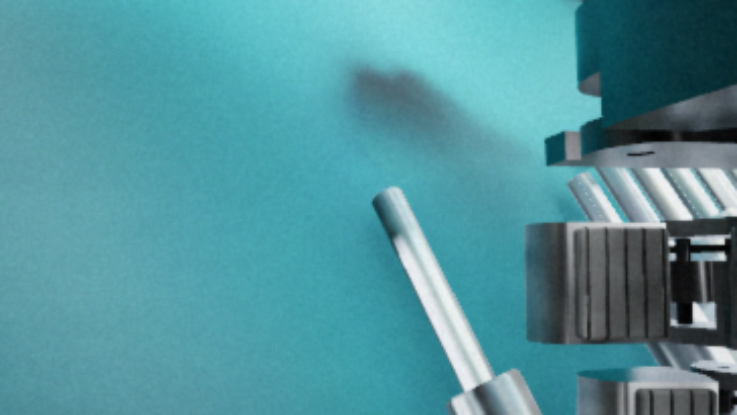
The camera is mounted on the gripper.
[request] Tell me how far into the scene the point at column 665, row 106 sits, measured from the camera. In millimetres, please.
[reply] 45 millimetres
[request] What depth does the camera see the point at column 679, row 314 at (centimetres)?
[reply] 11.0 centimetres
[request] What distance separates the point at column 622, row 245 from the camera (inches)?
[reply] 3.9 inches
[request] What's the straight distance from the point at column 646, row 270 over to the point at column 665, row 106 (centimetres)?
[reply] 6.4 centimetres
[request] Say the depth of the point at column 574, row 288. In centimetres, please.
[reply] 10.0 centimetres
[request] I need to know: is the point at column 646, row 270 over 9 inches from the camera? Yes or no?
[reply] no
